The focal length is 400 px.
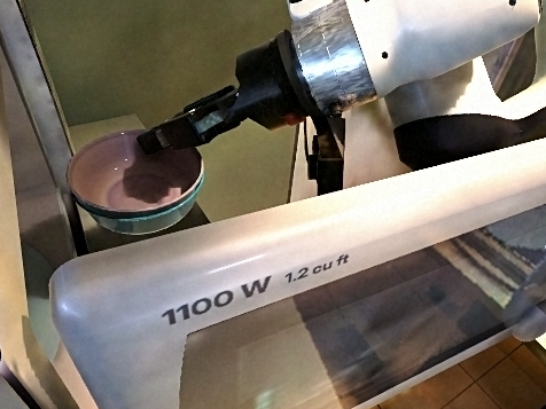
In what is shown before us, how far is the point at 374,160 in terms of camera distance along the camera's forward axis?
4.511 ft

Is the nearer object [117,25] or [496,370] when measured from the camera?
[117,25]

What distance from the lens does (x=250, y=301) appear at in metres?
0.166

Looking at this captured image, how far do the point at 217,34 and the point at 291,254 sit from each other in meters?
0.716

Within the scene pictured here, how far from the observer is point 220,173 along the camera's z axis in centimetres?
100.9

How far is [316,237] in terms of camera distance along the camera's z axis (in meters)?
0.165

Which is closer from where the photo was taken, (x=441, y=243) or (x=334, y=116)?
(x=441, y=243)

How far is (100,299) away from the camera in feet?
0.443

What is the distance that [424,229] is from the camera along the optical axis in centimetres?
19.3

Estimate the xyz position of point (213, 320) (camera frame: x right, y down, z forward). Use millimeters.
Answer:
(-24, 47, 163)

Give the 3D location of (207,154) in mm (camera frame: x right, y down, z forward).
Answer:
(-157, -120, 946)

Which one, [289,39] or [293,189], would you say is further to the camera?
[293,189]

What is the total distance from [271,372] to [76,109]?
0.673 metres

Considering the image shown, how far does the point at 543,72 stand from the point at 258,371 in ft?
1.457

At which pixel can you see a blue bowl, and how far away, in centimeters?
(178, 214), 35.2 centimeters

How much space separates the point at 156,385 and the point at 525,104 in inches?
15.70

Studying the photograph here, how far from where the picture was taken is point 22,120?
1.495 ft

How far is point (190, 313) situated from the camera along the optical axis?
0.154 m

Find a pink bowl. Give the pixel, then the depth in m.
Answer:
(146, 188), 0.390 m
